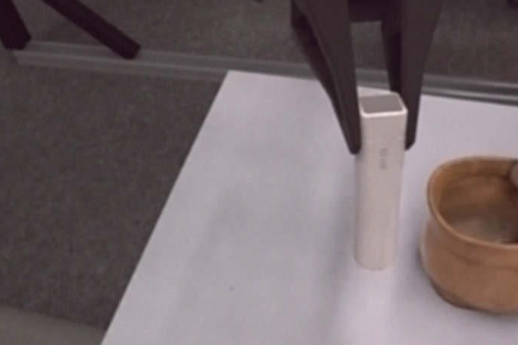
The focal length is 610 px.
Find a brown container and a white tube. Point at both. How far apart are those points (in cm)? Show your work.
Brown container: at (510, 231), depth ≈ 40.7 cm
White tube: at (378, 138), depth ≈ 25.7 cm
Gap in the image plane ≈ 12.4 cm
Depth gap = 40.7 - 25.7 = 15.0 cm
Total distance = sqrt(gap in the image plane^2 + depth gap^2) = sqrt(12.4^2 + 15.0^2) = 19.5 cm
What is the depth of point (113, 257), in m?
1.166
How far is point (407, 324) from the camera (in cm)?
38.0
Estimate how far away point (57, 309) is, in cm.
110.4
